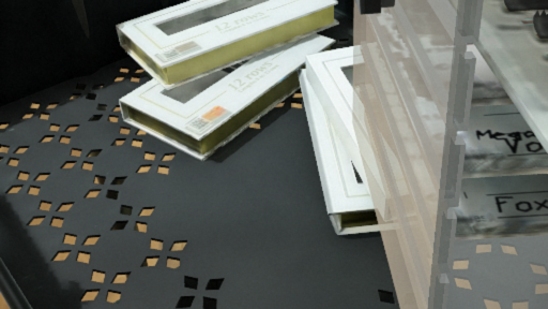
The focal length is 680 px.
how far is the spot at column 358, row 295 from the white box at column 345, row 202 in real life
42 millimetres.
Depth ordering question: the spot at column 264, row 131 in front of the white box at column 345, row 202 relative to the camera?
No.
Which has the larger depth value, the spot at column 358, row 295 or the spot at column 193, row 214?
The spot at column 193, row 214.
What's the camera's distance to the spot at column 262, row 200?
313 millimetres.
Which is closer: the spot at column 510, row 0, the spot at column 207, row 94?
The spot at column 510, row 0.
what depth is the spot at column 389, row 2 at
149 millimetres.
